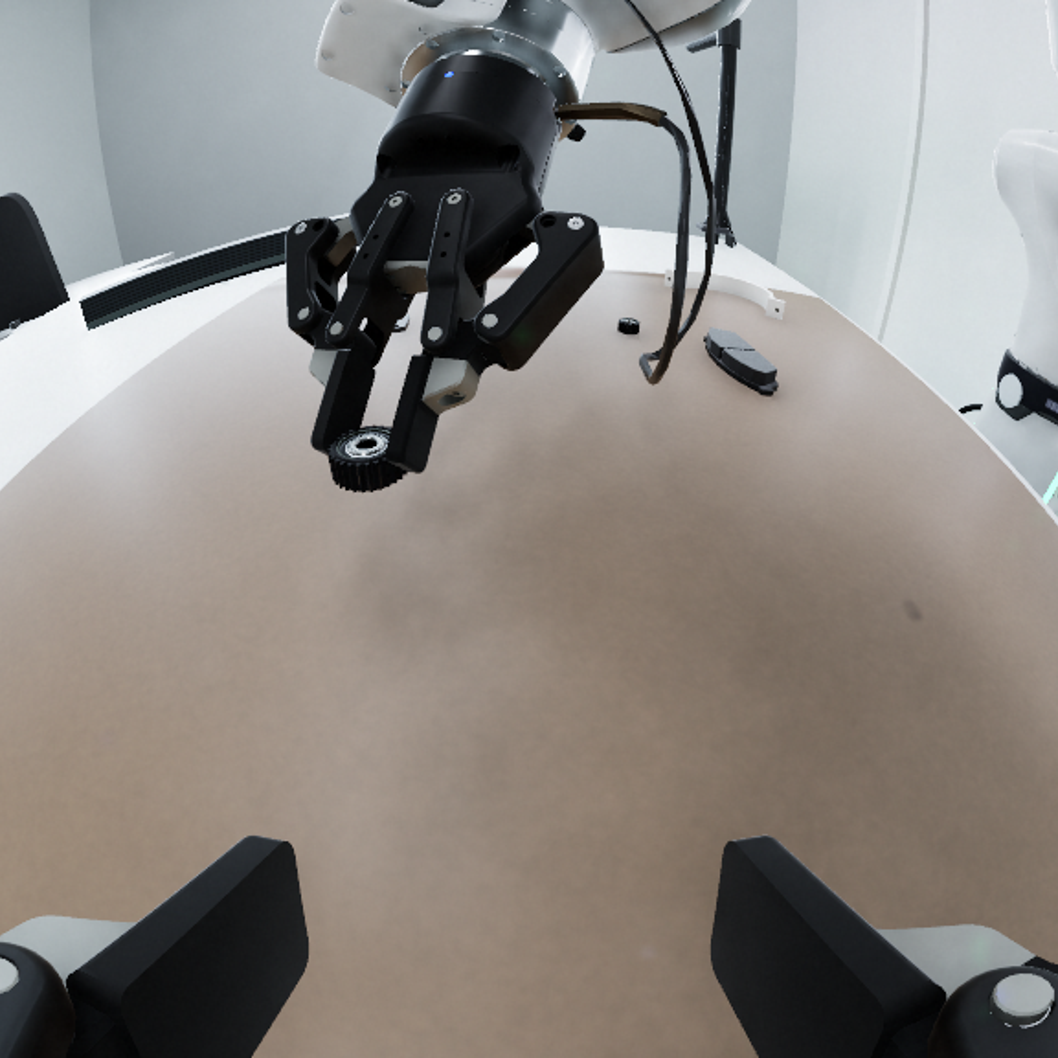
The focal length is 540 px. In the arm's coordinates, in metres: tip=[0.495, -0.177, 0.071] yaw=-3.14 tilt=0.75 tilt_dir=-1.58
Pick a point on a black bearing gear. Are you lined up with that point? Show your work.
Black bearing gear: at (373, 472)
Spot straight below the gripper: (513, 954)
Gap right in the picture ≈ -0.049 m
Gap up in the picture ≈ 0.133 m
Picture right, in the arm's axes = (cos(yaw), sin(yaw)) = (cos(-3.14), sin(-3.14)) = (-1.000, -0.002)
Picture up, in the arm's axes = (-sin(yaw), cos(yaw)) = (0.002, -1.000)
Move = gap right × picture right + gap up × picture up = -0.049 × (-1.000, -0.002) + 0.133 × (0.002, -1.000) = (0.049, -0.133) m
New position = tip + move = (0.495, -0.177) + (0.049, -0.133) = (0.544, -0.310) m
Distance to move = √(0.049² + (-0.133)²) = 0.142 m
Lined up (within 0.02 m)? 0.142 ≥ 0.02, so no
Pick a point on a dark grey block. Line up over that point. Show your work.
Dark grey block: at (720, 353)
Spot straight below the gripper: (513, 954)
Gap right in the picture ≈ 0.163 m
Gap up in the picture ≈ 0.392 m
Picture right, in the arm's axes = (cos(yaw), sin(yaw)) = (cos(-3.14), sin(-3.14)) = (-1.000, -0.002)
Picture up, in the arm's axes = (-sin(yaw), cos(yaw)) = (0.002, -1.000)
Move = gap right × picture right + gap up × picture up = 0.163 × (-1.000, -0.002) + 0.392 × (0.002, -1.000) = (-0.162, -0.392) m
New position = tip + move = (0.495, -0.177) + (-0.162, -0.392) = (0.333, -0.569) m
Distance to move = √((-0.162)² + (-0.392)²) = 0.424 m
Lined up before moving (within 0.02 m)? 0.424 ≥ 0.02, so no
